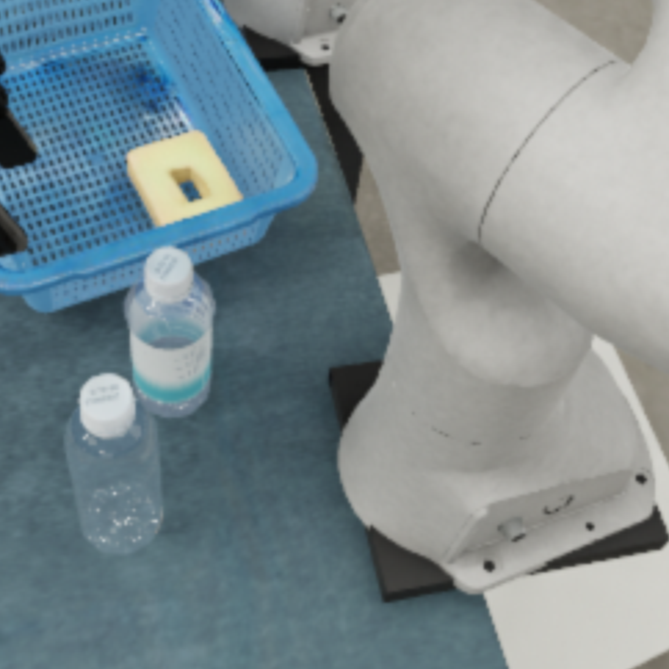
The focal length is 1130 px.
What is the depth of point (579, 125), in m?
0.486
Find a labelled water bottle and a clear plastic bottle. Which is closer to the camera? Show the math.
Labelled water bottle: pixel (167, 382), depth: about 77.5 cm
Clear plastic bottle: pixel (125, 471), depth: about 65.7 cm
Depths: 65.7 < 77.5
Closer: clear plastic bottle
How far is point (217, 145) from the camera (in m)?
0.973
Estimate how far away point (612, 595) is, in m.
1.348
